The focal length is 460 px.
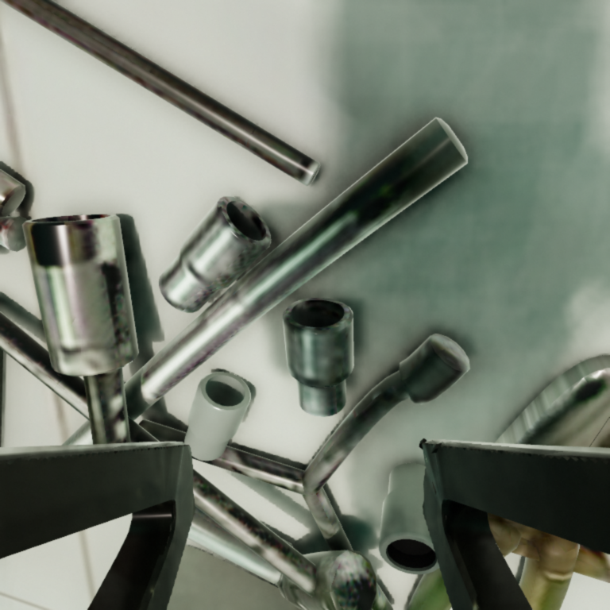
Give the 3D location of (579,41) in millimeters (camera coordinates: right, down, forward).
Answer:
(70, -67, 117)

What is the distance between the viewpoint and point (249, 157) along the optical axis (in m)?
0.15

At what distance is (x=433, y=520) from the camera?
79mm

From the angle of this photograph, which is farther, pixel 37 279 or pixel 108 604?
pixel 37 279

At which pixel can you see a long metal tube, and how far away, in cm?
[348, 220], 13.5 cm

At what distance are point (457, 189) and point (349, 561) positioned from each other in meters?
0.16

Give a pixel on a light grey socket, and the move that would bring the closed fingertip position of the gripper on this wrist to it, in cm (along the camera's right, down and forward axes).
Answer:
(210, 415), offset (-3.8, 1.1, 9.2)

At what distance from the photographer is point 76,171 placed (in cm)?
16.7

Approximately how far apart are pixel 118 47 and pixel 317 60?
0.192 feet

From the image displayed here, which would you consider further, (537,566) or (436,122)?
(537,566)

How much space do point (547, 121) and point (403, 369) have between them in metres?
0.09

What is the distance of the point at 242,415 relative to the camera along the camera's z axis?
0.19 metres

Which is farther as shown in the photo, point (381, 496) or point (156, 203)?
point (381, 496)

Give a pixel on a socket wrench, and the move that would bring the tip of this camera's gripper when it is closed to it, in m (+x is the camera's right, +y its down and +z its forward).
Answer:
[440,356], offset (0.044, -0.015, 0.063)

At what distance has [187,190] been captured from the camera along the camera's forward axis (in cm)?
16.0

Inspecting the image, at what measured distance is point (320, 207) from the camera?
15.2 centimetres

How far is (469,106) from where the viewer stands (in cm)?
12.9

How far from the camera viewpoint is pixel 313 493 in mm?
202

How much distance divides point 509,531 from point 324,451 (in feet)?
0.26

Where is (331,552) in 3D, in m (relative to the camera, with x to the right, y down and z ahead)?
(0.012, 0.110, 0.204)
